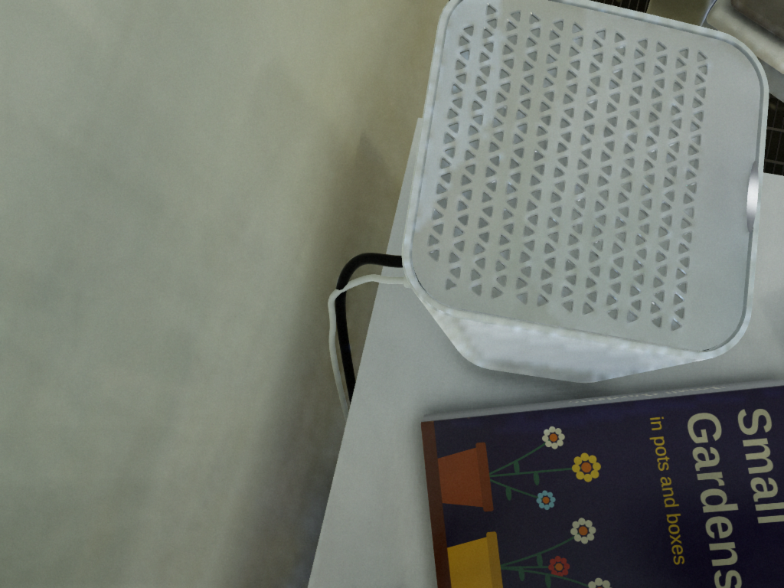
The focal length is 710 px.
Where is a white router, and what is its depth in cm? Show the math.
Location: (579, 213)
Endpoints: (414, 167), (759, 216)
Apparent size = √((759 - 414)² + (216 - 167)²) = 348 px
True size ≈ 10.5 cm
Distance = focal length · true size / apparent size = 710 · 10.5 / 348 = 21.4 cm
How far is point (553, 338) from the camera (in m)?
0.21
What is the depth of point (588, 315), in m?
0.20
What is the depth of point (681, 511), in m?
0.34
